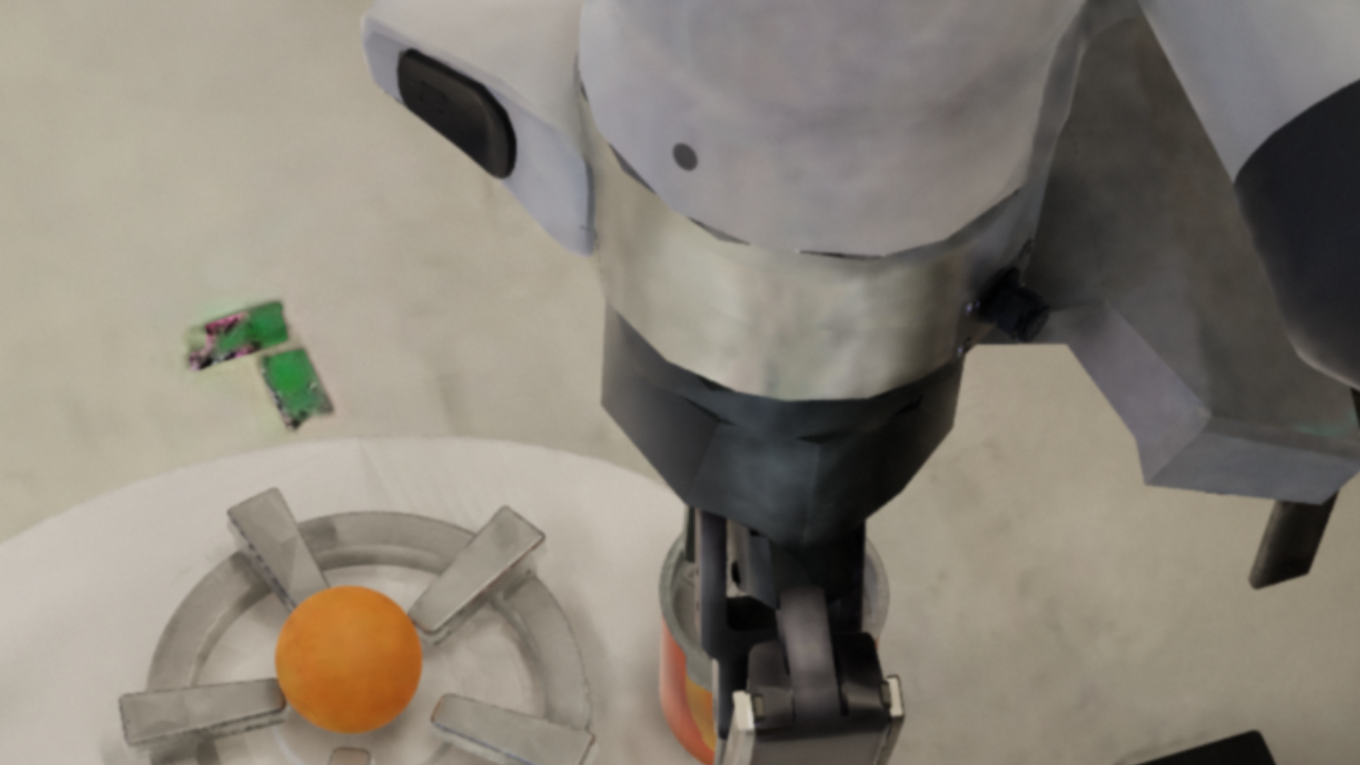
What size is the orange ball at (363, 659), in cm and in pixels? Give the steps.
Real size ≈ 4.2 cm
Opposite edges: (274, 659), (421, 659)
Size in pixels = 421 - 274 = 147 px
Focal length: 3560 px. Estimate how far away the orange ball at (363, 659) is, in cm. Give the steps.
Distance from the camera = focal length * real size / size in pixels = 3560 * 4.2 / 147 = 101.7 cm
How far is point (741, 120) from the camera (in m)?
0.59
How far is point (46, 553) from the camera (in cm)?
108.5
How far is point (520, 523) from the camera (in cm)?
106.2
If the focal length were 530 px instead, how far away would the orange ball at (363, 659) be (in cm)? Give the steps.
Distance from the camera = focal length * real size / size in pixels = 530 * 4.2 / 147 = 15.1 cm
